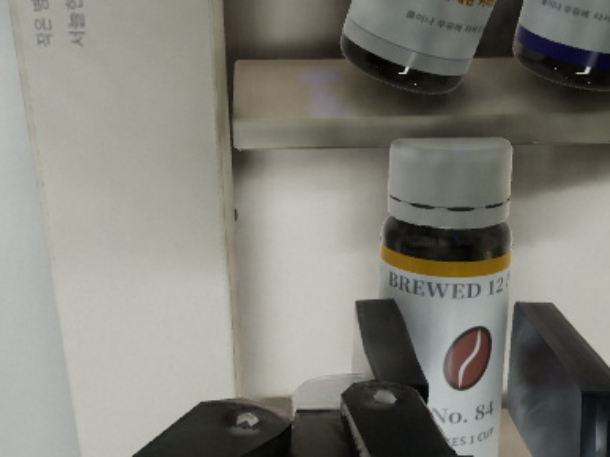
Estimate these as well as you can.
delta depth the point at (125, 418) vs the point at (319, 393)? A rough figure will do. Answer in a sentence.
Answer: Subtracting the depth of the point at (319, 393) from that of the point at (125, 418) gives 6 cm.
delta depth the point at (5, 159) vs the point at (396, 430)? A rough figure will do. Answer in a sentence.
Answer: Subtracting the depth of the point at (396, 430) from that of the point at (5, 159) gives 8 cm.
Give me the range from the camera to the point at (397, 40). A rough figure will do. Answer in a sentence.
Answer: Relative to the camera, the point at (397, 40) sits at a depth of 15 cm.
